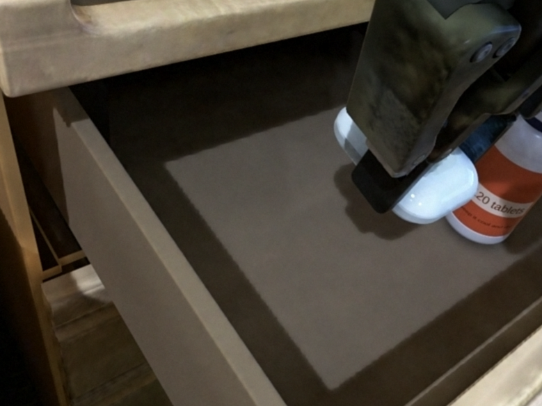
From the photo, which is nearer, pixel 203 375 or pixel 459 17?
pixel 459 17

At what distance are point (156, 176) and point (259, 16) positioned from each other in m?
0.14

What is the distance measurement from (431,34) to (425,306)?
0.763 ft

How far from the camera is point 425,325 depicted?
30.9 cm

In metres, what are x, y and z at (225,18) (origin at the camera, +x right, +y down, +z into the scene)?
(-0.019, -0.076, 0.223)

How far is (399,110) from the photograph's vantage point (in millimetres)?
140

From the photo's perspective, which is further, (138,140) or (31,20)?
(138,140)

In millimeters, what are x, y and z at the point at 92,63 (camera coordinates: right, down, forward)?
(-65, -51, 202)

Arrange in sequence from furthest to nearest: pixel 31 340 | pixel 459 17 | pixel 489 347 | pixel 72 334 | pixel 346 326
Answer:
pixel 31 340, pixel 72 334, pixel 346 326, pixel 489 347, pixel 459 17

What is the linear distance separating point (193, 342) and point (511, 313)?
0.715 ft

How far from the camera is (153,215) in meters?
0.21

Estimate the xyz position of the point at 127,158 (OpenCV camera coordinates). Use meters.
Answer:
(-0.091, -0.028, 0.349)

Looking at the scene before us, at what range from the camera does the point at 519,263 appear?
0.35m

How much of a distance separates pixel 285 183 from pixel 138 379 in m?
0.23

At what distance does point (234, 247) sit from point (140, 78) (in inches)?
4.50

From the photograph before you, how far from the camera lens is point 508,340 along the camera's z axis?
0.20 m

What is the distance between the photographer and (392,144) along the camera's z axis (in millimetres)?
152

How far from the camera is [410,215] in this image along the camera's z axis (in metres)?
0.20

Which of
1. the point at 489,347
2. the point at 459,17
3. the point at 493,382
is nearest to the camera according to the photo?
the point at 459,17

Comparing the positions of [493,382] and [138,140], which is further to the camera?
[138,140]

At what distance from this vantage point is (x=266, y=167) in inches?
14.44

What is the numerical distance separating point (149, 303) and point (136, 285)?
0.01 m

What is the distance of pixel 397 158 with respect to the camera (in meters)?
0.15
